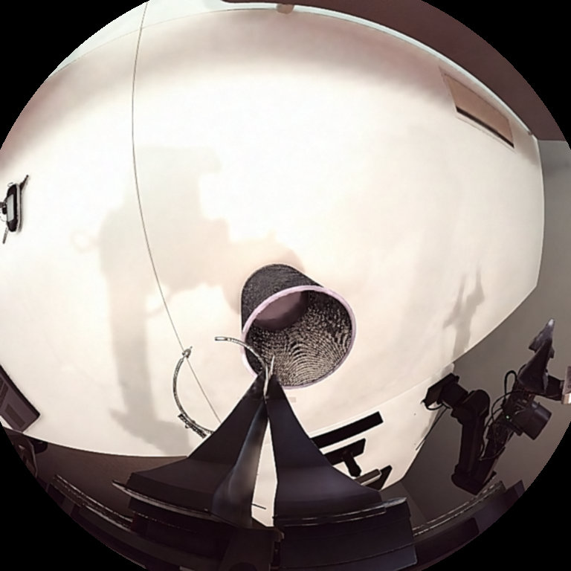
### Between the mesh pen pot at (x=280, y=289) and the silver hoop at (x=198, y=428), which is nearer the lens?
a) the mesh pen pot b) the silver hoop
b

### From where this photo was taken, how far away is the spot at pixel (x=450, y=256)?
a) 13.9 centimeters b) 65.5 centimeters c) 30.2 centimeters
c

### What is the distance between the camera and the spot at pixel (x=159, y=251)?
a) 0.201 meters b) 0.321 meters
a

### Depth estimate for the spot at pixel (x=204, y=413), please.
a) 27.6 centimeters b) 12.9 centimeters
a

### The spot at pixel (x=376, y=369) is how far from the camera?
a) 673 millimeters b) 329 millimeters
b

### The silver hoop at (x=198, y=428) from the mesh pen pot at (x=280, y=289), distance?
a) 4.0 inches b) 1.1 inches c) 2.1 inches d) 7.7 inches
a

